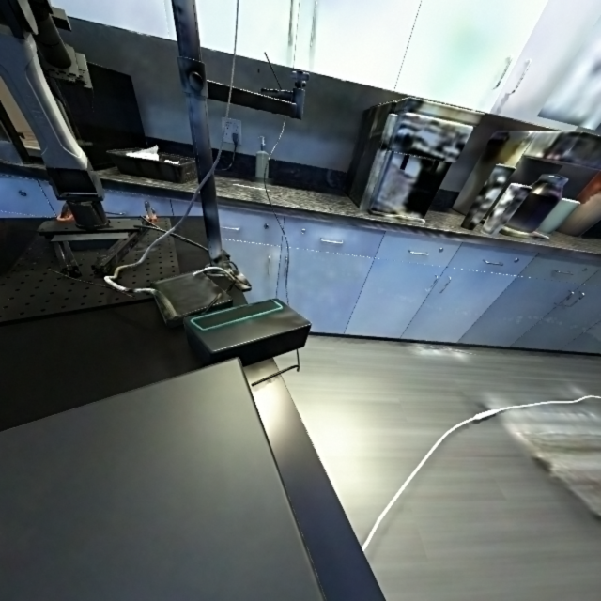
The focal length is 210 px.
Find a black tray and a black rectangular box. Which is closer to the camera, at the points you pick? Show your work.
Black tray: pixel (146, 166), depth ≈ 89.6 cm
Black rectangular box: pixel (256, 325), depth ≈ 34.2 cm
Comparison: 34.2 < 89.6
Closer to the camera: black rectangular box
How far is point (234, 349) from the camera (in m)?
0.31
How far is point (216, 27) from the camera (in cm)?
79.5
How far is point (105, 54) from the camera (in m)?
1.03
